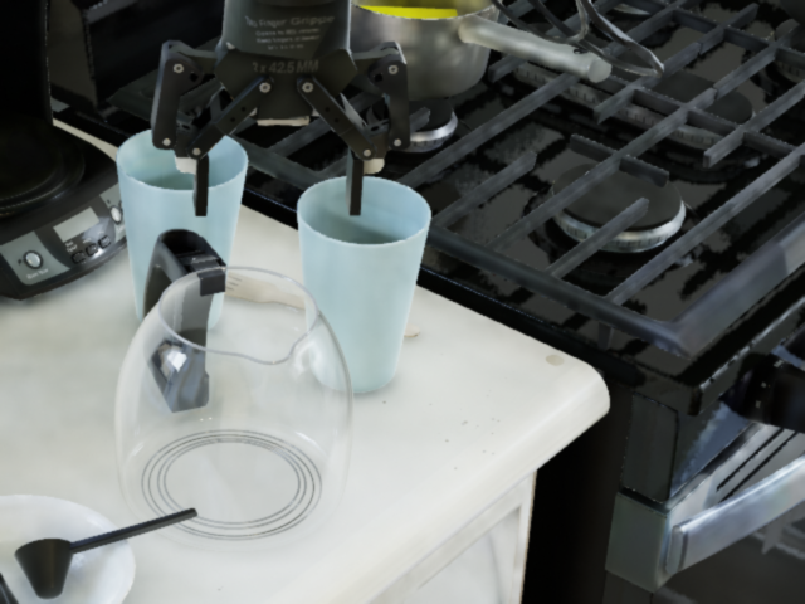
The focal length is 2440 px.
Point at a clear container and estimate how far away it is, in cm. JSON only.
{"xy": [227, 360], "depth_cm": 144.3}
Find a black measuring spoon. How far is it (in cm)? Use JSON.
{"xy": [33, 560], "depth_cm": 144.1}
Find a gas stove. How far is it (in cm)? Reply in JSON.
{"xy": [677, 339], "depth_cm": 167.7}
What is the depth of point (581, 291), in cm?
171.5
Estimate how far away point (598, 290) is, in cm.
184.2
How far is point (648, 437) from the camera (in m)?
1.733
